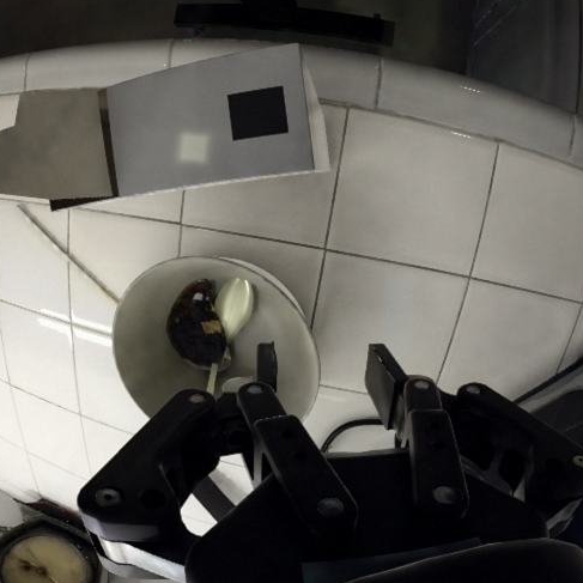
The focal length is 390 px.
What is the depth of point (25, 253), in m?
0.326
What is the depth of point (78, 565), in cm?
36.2
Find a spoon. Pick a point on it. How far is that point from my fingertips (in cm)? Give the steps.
Where the fingertips would meet: at (320, 360), depth ≈ 17.2 cm
Spoon: at (234, 298), depth ≈ 29.4 cm
Forward = object depth − fingertip depth = 29.4 − 17.2 = 12.2 cm
Right of the fingertips ≈ -5.2 cm
Down from the fingertips ≈ -2.2 cm
Straight-line distance = √(forward² + right² + down²) = √(12.2² + (-5.2)² + (-2.2)²) = 13.4 cm
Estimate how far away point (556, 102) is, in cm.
43.9
